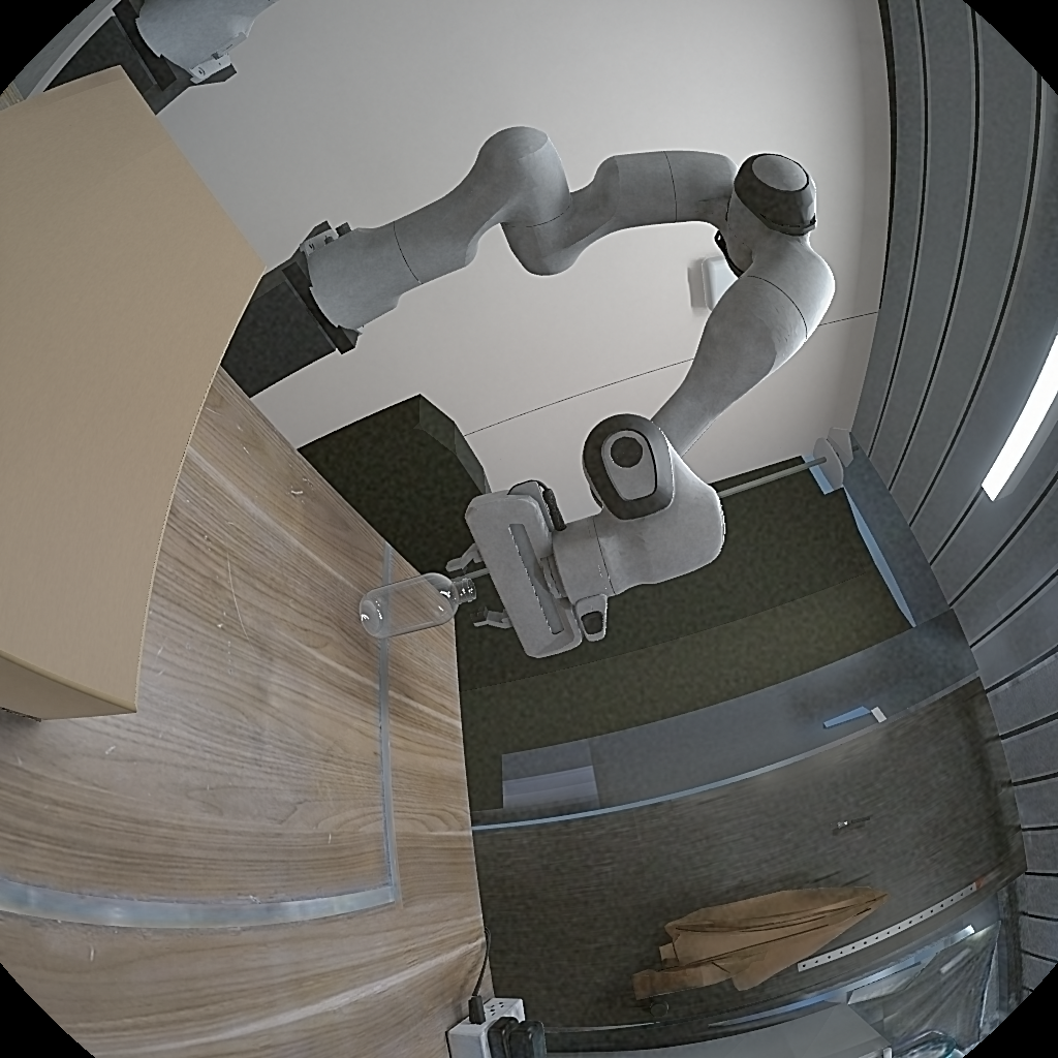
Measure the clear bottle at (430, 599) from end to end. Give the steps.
True size ≈ 13.9 cm
Opposite edges: (360, 617), (475, 588)
Size in pixels = √((475 - 360)² + (617 - 588)²) = 119 px
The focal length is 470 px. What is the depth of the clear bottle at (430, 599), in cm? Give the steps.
Distance = focal length · true size / size in pixels = 470 · 13.9 / 119 = 54.9 cm
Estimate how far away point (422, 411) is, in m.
1.477
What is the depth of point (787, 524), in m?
1.854
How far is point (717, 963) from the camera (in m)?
0.968
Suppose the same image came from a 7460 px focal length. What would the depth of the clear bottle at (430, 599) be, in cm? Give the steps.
Distance = focal length · true size / size in pixels = 7460 · 13.9 / 119 = 871.4 cm
